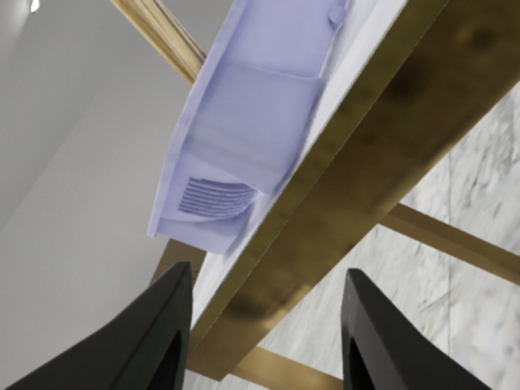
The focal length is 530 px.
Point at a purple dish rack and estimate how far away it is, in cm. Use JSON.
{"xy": [210, 174], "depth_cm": 42.0}
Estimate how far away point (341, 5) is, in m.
0.461
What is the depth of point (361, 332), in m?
0.096
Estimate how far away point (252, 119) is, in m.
0.379
